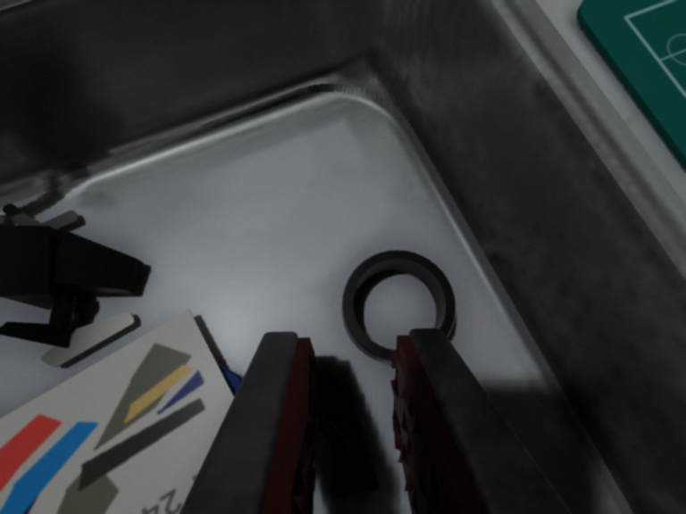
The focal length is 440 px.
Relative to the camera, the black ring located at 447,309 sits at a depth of 3 inches.
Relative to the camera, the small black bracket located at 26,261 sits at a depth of 3 inches.
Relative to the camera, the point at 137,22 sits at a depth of 3 inches.
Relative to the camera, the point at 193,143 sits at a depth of 4 inches.
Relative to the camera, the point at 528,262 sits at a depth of 3 inches.
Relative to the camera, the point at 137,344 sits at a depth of 4 inches.
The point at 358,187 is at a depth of 4 inches.
